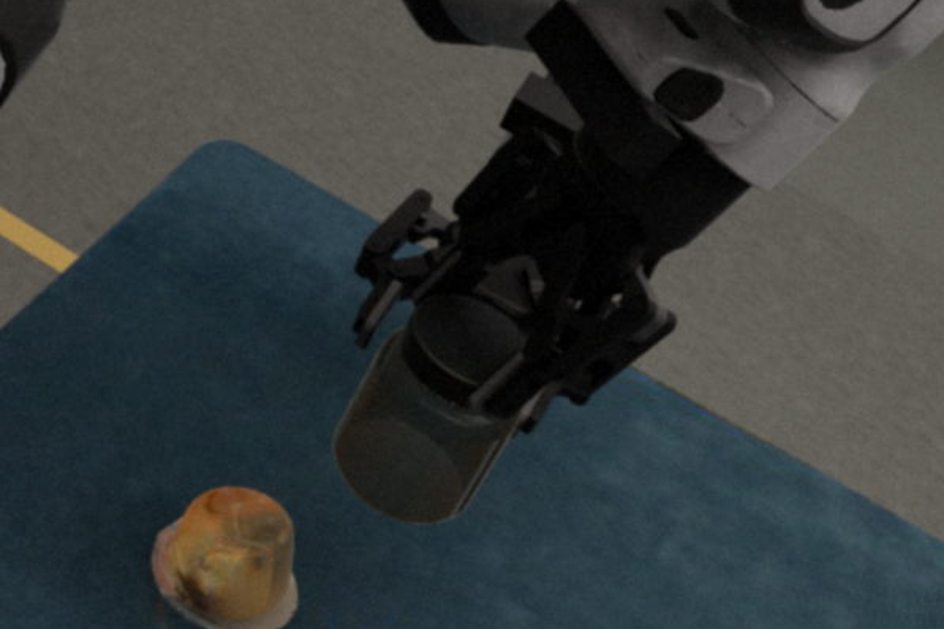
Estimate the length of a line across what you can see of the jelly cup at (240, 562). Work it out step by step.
Actual size ≈ 8.5 cm
Edges: (151, 562), (292, 562)
Size in pixels = 292 − 151 = 141 px
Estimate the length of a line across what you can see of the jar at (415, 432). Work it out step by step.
Actual size ≈ 7.7 cm
Edges: (355, 395), (485, 476)
Size in pixels = √((485 − 355)² + (476 − 395)²) = 153 px
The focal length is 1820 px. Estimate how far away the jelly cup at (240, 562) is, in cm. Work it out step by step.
Depth = focal length × actual size / size in pixels = 1820 × 8.5 / 141 = 109.7 cm
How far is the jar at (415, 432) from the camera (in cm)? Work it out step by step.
Depth = focal length × actual size / size in pixels = 1820 × 7.7 / 153 = 91.6 cm
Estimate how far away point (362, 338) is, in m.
0.968
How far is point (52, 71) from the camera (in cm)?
283.4
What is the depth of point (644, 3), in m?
0.795
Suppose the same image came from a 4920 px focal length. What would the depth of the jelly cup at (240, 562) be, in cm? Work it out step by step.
Depth = focal length × actual size / size in pixels = 4920 × 8.5 / 141 = 296.6 cm
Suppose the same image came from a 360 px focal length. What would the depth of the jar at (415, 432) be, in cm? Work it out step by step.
Depth = focal length × actual size / size in pixels = 360 × 7.7 / 153 = 18.1 cm
